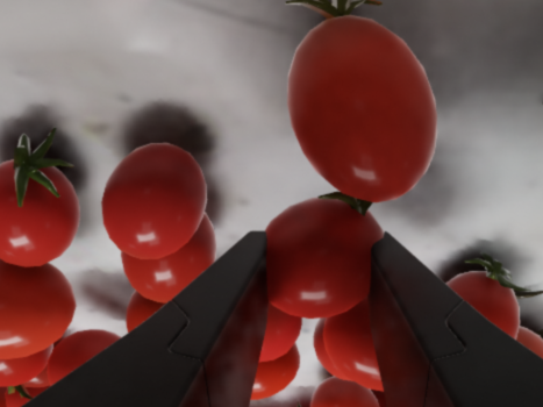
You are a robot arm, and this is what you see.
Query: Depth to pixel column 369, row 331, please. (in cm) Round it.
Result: Somewhere near 15 centimetres.
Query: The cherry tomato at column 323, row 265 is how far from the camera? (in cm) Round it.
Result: The cherry tomato at column 323, row 265 sits about 13 centimetres away.
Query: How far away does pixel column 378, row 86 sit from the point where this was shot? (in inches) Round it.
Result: Its depth is about 4 inches.
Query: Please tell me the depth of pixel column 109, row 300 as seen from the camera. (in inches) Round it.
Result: Looks like 9 inches.
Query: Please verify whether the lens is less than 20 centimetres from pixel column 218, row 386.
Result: Yes
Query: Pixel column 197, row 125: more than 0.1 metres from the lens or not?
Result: Yes
